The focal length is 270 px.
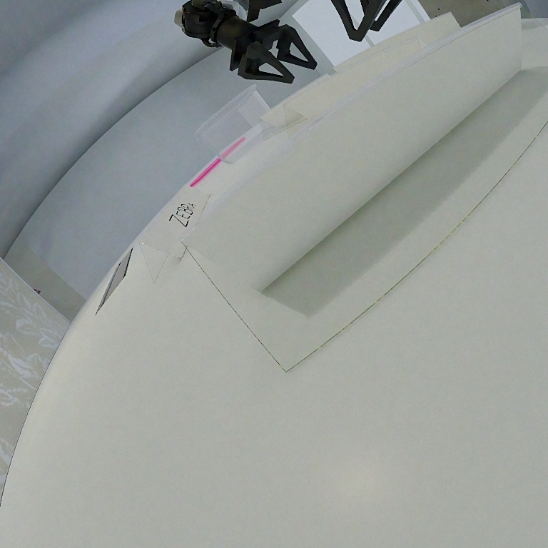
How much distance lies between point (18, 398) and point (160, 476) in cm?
111.4

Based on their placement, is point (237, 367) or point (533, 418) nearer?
point (533, 418)

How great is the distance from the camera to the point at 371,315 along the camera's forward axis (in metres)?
0.065

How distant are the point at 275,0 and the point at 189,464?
462mm

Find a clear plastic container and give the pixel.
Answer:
(224, 128)

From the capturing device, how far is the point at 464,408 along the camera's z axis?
0.035 meters

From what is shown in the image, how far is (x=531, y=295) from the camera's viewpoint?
0.037m

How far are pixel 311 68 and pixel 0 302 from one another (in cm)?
160.7

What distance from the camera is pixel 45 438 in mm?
211

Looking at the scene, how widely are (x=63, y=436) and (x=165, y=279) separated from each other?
182 mm

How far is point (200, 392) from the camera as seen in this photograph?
8.9 centimetres

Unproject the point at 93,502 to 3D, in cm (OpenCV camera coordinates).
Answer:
(-8.6, 10.9, 7.7)

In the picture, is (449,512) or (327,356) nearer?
(449,512)

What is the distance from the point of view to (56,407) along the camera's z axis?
0.854 feet

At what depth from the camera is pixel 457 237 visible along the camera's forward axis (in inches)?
2.36

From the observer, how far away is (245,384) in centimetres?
7.7

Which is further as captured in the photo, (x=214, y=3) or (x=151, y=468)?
(x=214, y=3)

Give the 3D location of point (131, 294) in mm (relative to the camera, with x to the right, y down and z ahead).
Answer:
(-179, 26, 312)
